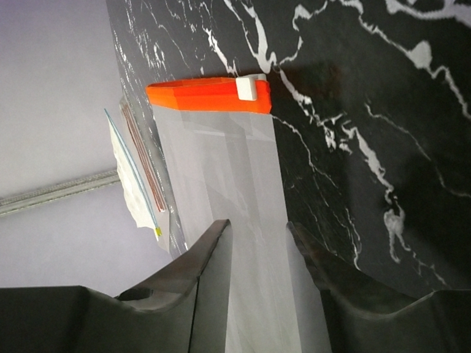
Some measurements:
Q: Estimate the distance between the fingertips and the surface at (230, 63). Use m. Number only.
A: 0.115
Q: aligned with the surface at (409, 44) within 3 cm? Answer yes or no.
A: No
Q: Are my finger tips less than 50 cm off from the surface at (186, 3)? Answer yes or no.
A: Yes
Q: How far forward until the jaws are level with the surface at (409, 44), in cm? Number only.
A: 1.3
